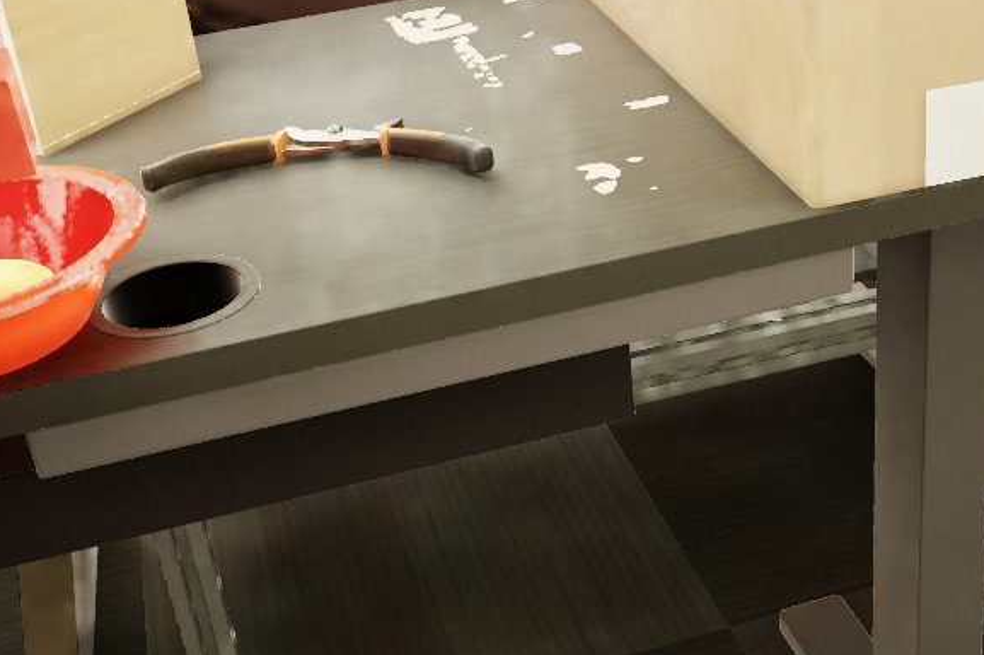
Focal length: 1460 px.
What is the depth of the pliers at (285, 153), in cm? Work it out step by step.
True size: about 18.4 cm
Edges: (156, 162), (479, 142)
Size in the image = sqrt((479 - 156)^2 + (162 - 142)^2) = 324 px
Depth = focal length * true size / size in the image = 1460 * 18.4 / 324 = 82.9 cm
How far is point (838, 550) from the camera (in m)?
1.63
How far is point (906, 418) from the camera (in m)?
1.12
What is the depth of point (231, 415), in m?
0.68
